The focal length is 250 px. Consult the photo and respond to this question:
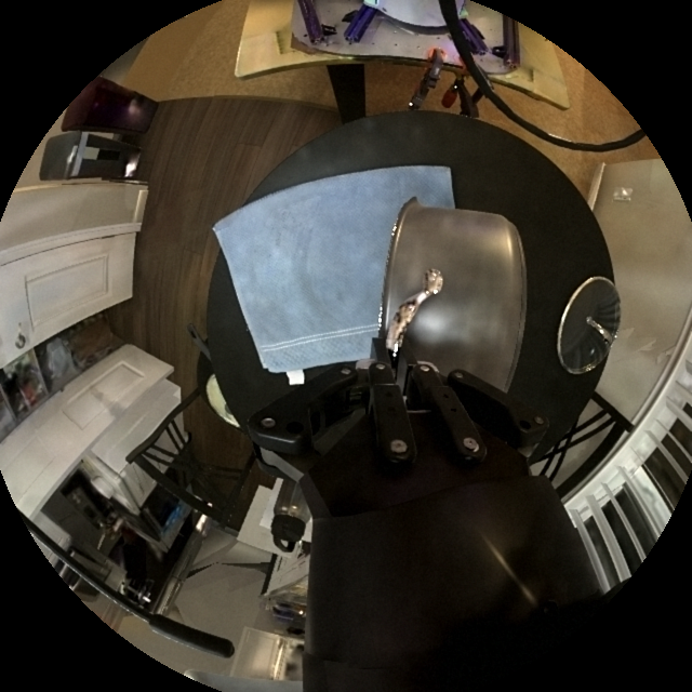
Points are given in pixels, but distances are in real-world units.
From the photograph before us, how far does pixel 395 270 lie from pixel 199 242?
1.373 m

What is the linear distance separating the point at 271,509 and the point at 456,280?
152.1 cm

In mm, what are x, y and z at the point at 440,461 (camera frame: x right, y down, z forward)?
(31, 38, 74)

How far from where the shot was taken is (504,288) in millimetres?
152

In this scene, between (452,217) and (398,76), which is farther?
(398,76)

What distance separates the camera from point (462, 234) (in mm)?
173

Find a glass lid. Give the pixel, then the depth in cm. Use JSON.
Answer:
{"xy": [598, 313], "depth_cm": 36.4}

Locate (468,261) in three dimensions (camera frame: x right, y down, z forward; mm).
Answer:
(90, -62, 164)

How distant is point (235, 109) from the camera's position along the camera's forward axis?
81.1 cm

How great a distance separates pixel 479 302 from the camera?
0.521 ft

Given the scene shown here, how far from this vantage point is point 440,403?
0.093 meters

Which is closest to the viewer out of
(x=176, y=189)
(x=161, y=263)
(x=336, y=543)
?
(x=336, y=543)

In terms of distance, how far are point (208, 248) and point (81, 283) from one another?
817mm

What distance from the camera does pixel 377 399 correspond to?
94 millimetres

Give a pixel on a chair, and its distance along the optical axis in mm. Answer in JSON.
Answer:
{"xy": [202, 375], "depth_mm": 912}

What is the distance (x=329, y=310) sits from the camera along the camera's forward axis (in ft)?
1.511

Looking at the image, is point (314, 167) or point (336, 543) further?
point (314, 167)

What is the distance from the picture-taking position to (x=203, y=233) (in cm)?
112.0

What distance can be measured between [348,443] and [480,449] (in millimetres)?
45
